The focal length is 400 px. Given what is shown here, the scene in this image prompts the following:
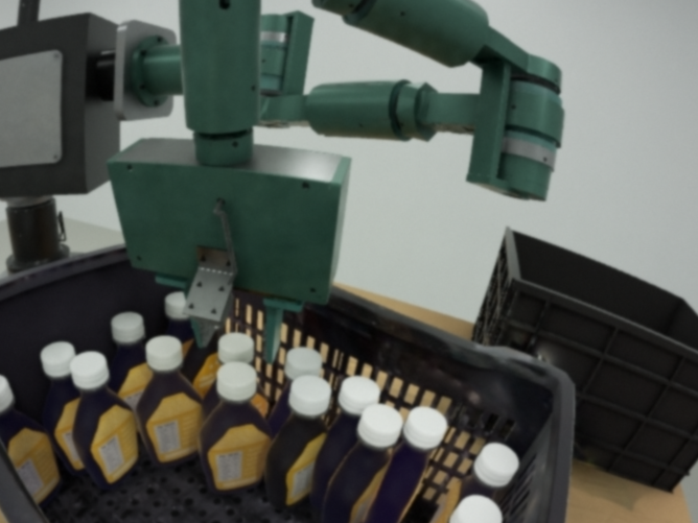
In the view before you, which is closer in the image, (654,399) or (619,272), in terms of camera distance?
(654,399)

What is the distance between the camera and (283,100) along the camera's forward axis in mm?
468

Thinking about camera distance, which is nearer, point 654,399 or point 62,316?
point 62,316

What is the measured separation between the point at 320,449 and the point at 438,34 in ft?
1.22

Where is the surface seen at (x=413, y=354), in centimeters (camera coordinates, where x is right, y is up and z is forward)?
(6.1, -8.5, 35.9)

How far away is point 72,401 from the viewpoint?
314 mm

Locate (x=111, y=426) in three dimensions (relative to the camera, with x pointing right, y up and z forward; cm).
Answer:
(-23.8, -16.2, 32.2)

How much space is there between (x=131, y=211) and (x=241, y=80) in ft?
0.39

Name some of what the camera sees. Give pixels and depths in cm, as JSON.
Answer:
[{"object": "syrup bottle", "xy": [373, 423], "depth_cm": 31.3}]

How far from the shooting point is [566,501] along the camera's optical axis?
0.585 feet

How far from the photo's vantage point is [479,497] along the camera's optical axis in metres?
0.25

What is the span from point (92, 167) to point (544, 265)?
869 mm

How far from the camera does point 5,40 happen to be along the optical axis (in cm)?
37.2

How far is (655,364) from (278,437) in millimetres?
532

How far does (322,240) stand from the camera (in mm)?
229

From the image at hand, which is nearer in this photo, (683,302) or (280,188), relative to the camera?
(280,188)

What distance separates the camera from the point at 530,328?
0.51 meters

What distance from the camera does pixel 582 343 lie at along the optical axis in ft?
1.60
